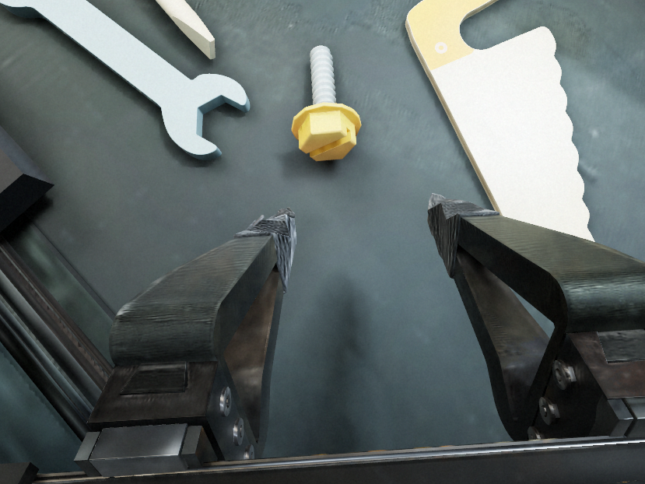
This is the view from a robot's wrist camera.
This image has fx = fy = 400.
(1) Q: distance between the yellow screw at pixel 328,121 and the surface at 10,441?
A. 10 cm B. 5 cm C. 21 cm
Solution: C
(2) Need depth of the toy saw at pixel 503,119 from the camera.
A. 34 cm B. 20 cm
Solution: B
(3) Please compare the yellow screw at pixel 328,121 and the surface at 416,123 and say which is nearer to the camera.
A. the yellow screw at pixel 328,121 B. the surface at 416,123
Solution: A
